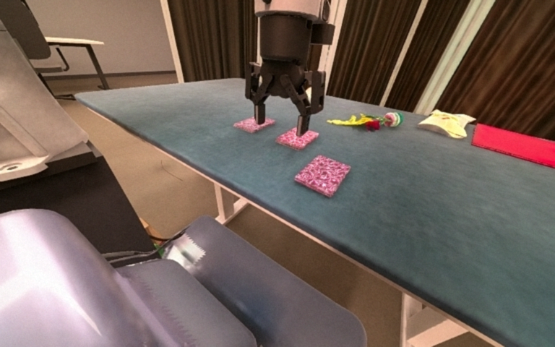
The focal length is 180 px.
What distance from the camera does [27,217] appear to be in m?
0.148

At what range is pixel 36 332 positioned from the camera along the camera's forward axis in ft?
0.300

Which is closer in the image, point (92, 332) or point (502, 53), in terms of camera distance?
point (92, 332)

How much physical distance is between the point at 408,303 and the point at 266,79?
3.420ft

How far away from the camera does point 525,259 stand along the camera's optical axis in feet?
0.601

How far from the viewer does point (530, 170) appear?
0.348 metres

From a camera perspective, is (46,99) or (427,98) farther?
(427,98)

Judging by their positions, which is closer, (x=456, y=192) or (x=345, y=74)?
(x=456, y=192)

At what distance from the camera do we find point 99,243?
0.328 meters

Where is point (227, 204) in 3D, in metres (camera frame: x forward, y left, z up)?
(1.009, 0.287, -0.180)

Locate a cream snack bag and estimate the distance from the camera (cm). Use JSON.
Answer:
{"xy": [456, 123], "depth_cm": 47.7}

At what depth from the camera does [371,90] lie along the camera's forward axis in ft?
3.331

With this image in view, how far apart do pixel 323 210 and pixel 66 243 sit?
0.237 metres

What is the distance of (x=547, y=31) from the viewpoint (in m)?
0.457

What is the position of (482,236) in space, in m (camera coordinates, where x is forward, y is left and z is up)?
(0.204, -0.236, -0.072)

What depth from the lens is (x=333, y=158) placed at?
1.066 feet

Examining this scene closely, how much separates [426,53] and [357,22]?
31.1 cm

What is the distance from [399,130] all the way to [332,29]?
1.096 feet
